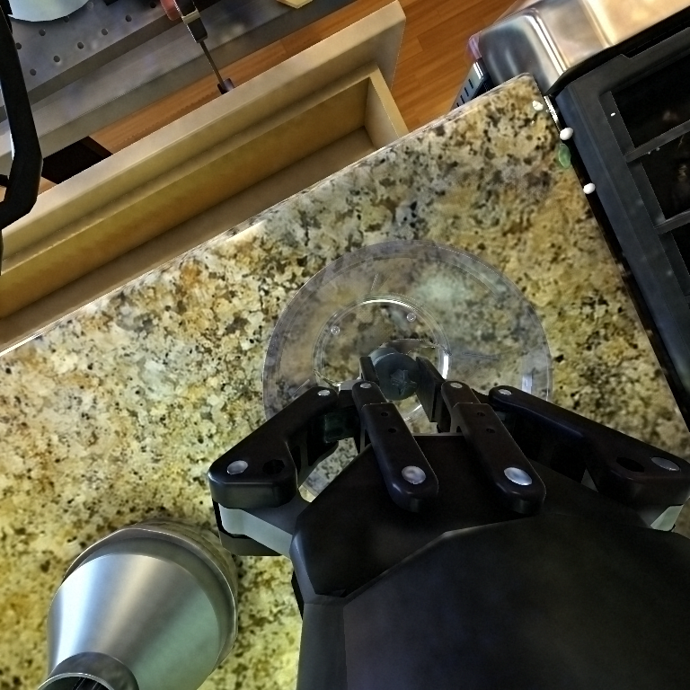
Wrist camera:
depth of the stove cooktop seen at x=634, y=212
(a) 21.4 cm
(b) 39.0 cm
a
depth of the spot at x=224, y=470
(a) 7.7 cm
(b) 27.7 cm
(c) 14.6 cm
a
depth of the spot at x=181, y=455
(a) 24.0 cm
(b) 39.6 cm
a
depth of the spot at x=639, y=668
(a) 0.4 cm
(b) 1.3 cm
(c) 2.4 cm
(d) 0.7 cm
c
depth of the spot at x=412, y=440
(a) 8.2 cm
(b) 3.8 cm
a
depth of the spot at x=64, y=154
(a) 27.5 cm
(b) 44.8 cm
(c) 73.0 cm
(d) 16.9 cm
b
